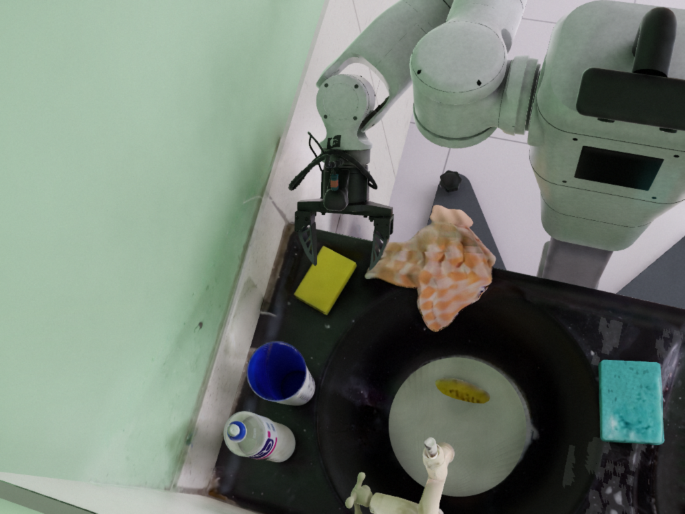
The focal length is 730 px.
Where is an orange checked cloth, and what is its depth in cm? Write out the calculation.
Location: (437, 251)
Edge pixels: (408, 240), (480, 296)
Span in the image = √((480 - 408)² + (296 - 240)²) = 91 px
Real span ≈ 16.1 cm
Depth = focal length · real span / span in the image = 730 · 16.1 / 91 = 129.2 cm
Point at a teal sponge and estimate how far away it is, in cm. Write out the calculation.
Location: (639, 400)
Edge pixels: (630, 360), (632, 443)
Span in the image = √((632 - 630)² + (443 - 360)²) = 83 px
Real span ≈ 12.9 cm
Depth = focal length · real span / span in the image = 730 · 12.9 / 83 = 113.5 cm
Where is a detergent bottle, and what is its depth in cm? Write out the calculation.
Location: (274, 435)
Edge pixels: (252, 458), (266, 417)
Span in the image = √((266 - 252)² + (458 - 417)²) = 43 px
Real span ≈ 6.5 cm
Depth = focal length · real span / span in the image = 730 · 6.5 / 43 = 110.3 cm
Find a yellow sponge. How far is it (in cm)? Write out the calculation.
Location: (322, 296)
Edge pixels: (310, 305), (340, 255)
Span in the image = √((340 - 310)² + (305 - 255)²) = 58 px
Real span ≈ 10.7 cm
Depth = focal length · real span / span in the image = 730 · 10.7 / 58 = 134.7 cm
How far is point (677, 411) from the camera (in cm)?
121.7
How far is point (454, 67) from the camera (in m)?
0.855
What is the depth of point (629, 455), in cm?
115.9
